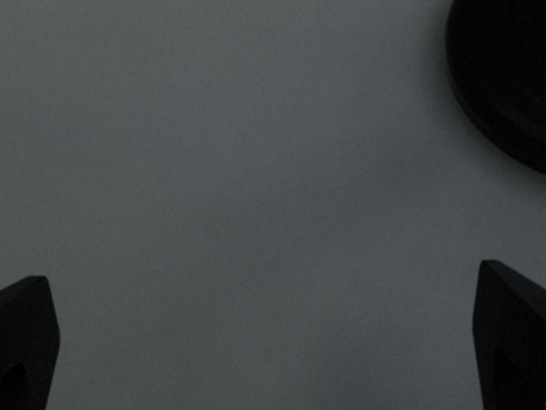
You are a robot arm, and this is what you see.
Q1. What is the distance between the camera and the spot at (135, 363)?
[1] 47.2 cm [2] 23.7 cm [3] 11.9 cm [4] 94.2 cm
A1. [2]

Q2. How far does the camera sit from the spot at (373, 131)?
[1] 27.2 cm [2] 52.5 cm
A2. [1]

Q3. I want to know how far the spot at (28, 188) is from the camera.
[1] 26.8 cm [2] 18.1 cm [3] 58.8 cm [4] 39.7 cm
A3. [1]

